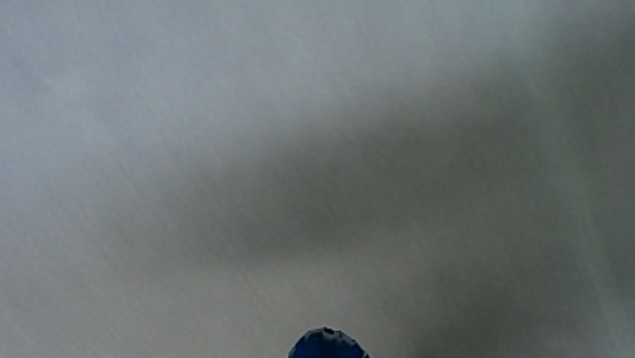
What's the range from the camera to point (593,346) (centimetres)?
approximately 14.4 centimetres
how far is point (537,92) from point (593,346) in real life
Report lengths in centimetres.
approximately 7.0 centimetres
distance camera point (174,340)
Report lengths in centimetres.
approximately 16.7 centimetres
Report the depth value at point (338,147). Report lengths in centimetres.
approximately 12.7 centimetres
